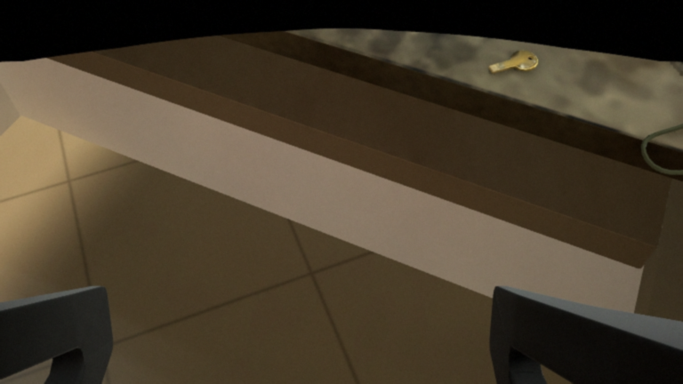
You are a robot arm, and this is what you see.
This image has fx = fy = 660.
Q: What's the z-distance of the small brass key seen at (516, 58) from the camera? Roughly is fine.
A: 44 cm
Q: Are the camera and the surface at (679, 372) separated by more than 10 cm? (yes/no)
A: no
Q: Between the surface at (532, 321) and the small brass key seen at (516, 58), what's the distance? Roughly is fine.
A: 37 cm
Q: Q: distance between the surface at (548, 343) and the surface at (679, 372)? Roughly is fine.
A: 4 cm
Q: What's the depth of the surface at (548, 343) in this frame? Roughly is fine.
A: 10 cm
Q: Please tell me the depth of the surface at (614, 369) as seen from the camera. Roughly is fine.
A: 8 cm
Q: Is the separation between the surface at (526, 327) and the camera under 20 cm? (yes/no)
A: yes
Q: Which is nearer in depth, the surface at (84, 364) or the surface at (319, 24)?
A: the surface at (319, 24)
